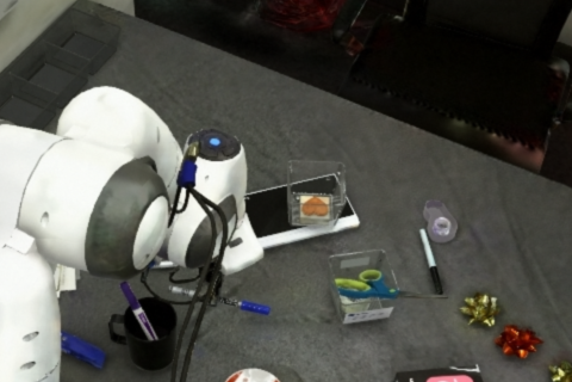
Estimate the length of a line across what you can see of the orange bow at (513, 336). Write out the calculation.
Physical size ≈ 5.7 cm
Opposite edges: (504, 327), (529, 352)
Size in pixels = √((529 − 504)² + (352 − 327)²) = 35 px
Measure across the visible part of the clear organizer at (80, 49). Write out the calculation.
Physical size ≈ 13.4 cm
Opposite edges: (28, 48), (74, 95)
Size in pixels = √((74 − 28)² + (95 − 48)²) = 66 px
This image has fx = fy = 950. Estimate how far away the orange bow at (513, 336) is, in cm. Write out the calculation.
Depth = focal length × physical size ÷ size in pixels = 950 × 5.7 ÷ 35 = 154.7 cm
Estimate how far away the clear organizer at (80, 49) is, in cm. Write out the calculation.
Depth = focal length × physical size ÷ size in pixels = 950 × 13.4 ÷ 66 = 192.9 cm
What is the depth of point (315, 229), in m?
1.684
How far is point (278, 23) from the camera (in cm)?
308.0
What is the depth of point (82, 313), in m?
1.597
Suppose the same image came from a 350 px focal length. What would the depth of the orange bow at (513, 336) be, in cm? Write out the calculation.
Depth = focal length × physical size ÷ size in pixels = 350 × 5.7 ÷ 35 = 57.0 cm
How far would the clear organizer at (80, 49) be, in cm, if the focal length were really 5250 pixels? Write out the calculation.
Depth = focal length × physical size ÷ size in pixels = 5250 × 13.4 ÷ 66 = 1065.9 cm
